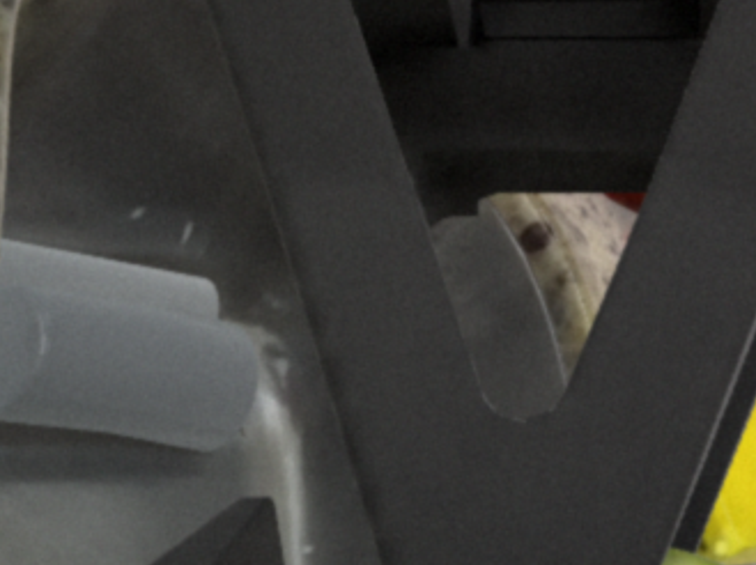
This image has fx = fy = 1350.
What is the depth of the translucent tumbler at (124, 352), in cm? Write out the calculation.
True size ≈ 5.5 cm
Edges: (112, 434), (132, 301)
Apparent size = √((132 − 112)² + (434 − 301)²) = 134 px
Depth = focal length × true size ÷ apparent size = 1350 × 5.5 ÷ 134 = 55.4 cm
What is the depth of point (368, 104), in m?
0.095
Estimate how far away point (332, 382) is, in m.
0.091
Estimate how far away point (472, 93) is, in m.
0.152
